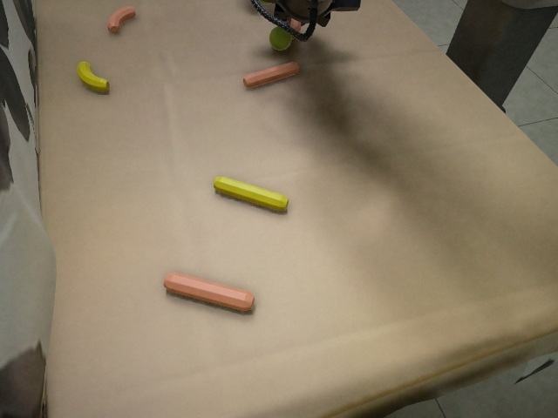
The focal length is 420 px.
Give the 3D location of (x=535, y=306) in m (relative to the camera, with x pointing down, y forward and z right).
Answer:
(0.095, 0.405, 0.249)

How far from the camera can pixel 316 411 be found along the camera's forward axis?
339 mm

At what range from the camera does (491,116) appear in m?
0.576

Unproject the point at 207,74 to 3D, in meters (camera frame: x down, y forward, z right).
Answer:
(-0.194, 0.601, -0.104)

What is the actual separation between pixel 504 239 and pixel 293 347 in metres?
0.261

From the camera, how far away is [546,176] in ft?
1.679

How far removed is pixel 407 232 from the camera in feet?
1.478

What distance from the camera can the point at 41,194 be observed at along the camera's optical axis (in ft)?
1.499

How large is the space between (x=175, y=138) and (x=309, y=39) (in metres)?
0.297

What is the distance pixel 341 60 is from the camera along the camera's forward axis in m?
0.638

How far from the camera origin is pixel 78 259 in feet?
1.349

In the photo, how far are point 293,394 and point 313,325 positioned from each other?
6.3cm

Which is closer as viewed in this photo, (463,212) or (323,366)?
(323,366)

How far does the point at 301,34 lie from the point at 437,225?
0.264 meters

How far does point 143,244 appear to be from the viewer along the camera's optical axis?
1.396 feet

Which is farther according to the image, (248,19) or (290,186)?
(248,19)
